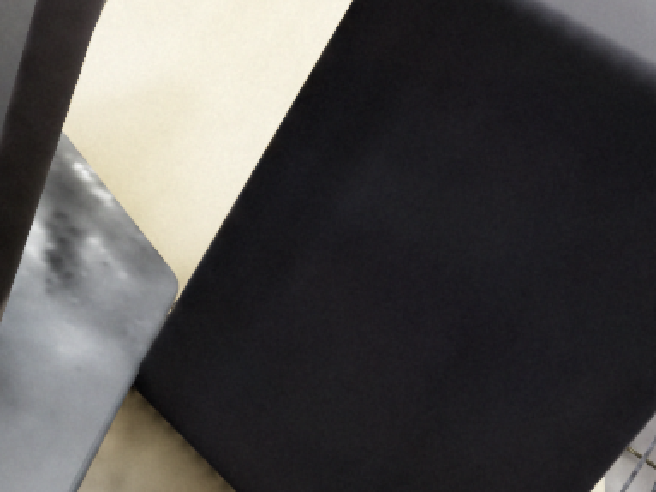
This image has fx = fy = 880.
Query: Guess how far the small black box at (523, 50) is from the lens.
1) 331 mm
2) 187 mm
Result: 2)
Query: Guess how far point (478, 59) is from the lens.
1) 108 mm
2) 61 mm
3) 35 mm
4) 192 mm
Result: 4)
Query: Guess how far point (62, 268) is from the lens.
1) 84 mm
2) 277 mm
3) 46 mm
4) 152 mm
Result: 2)
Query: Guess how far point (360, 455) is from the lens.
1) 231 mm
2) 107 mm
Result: 1)
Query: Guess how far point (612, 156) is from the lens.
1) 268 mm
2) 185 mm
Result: 2)
